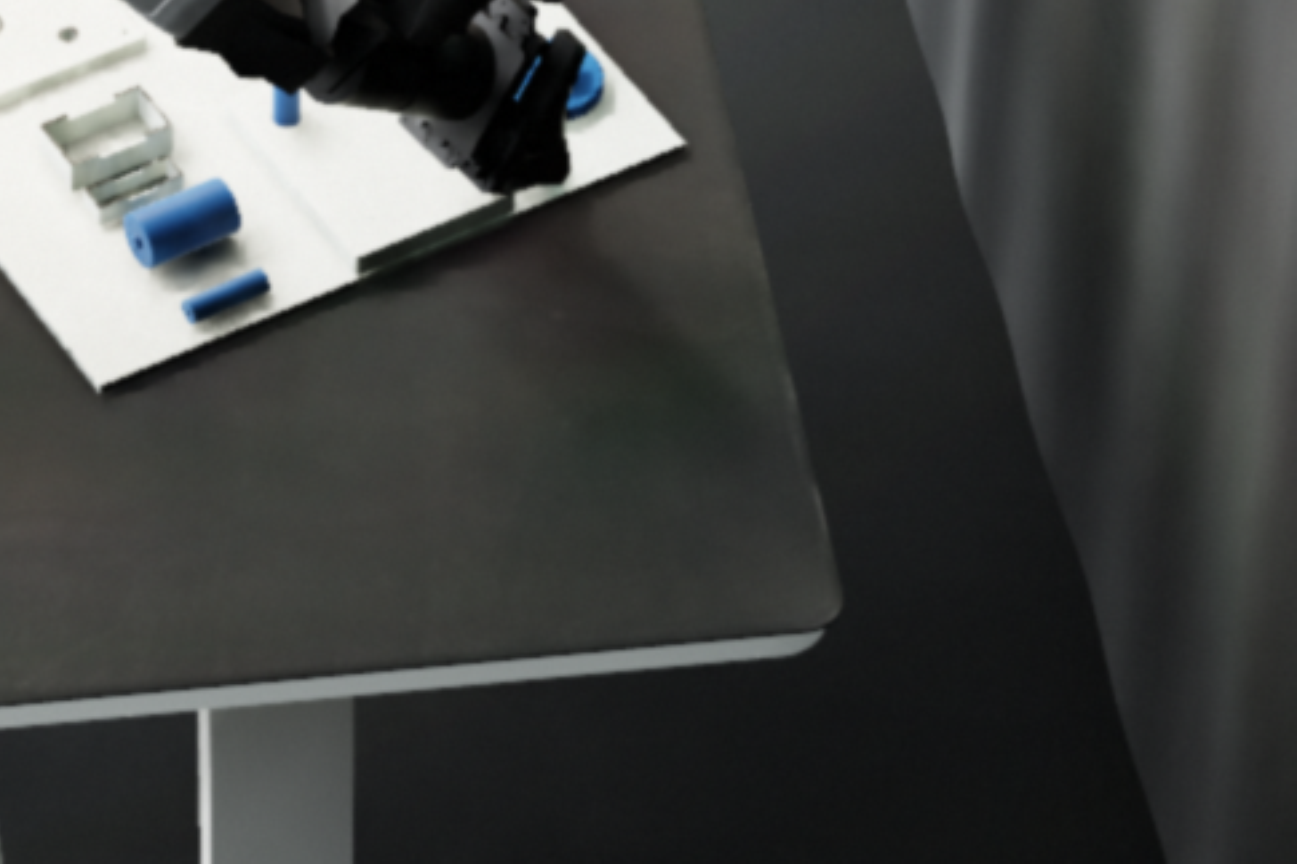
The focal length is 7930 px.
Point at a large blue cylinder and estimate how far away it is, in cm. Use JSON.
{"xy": [193, 209], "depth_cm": 445.5}
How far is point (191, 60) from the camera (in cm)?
459.3
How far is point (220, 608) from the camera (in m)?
4.280
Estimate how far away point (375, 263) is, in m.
4.462
